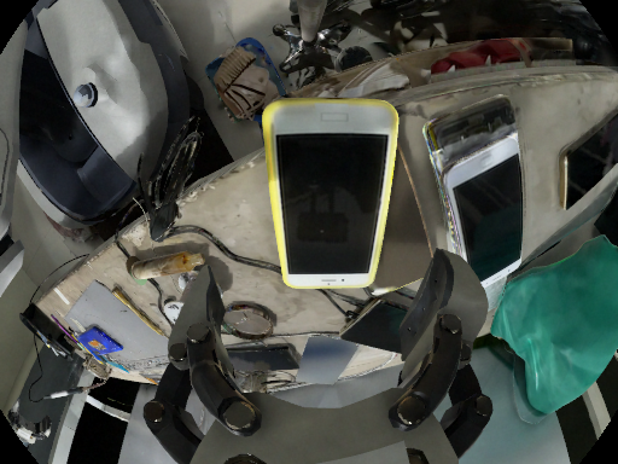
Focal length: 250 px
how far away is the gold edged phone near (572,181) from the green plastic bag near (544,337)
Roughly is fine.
7 inches

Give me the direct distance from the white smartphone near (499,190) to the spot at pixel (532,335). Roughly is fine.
8 inches

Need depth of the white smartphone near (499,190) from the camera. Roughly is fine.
6 inches

